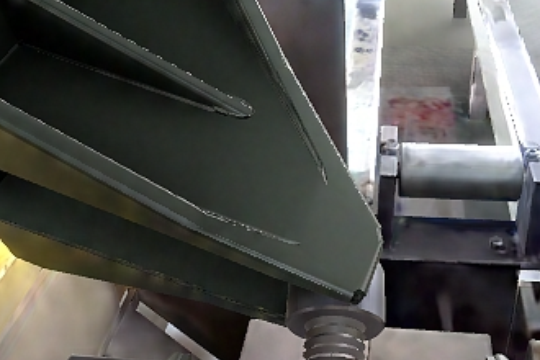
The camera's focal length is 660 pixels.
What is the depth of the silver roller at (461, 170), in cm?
61.1
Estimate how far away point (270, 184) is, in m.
0.106
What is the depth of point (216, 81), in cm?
11.8
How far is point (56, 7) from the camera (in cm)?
11.1
